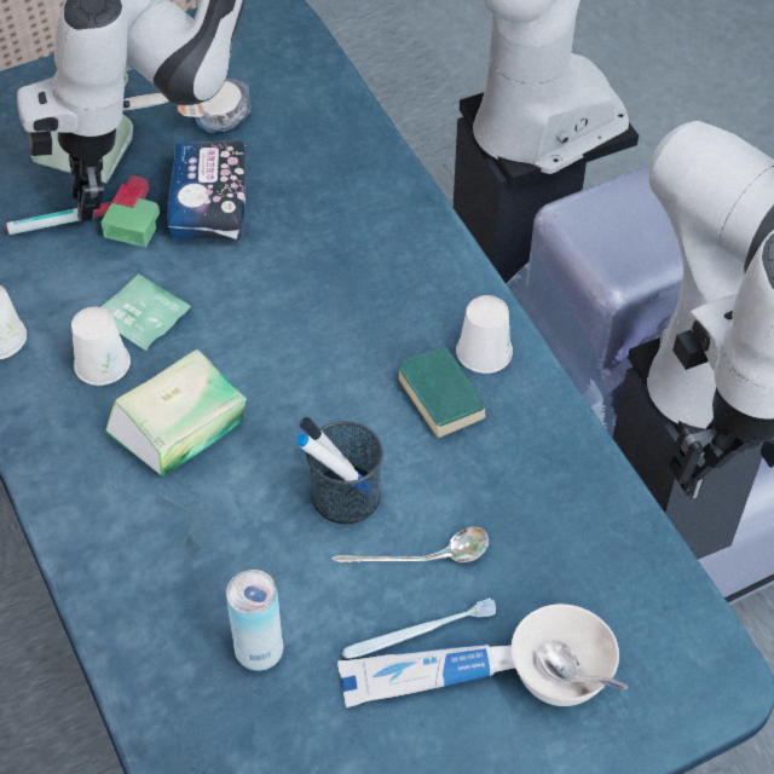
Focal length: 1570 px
Looking at the green tea bag packet and the cream bowl seen at (579,635), the camera sits closer to the cream bowl.
Between the light blue drink can and the white paper cup seen at (485,333), the one that lies farther from the camera is the white paper cup.
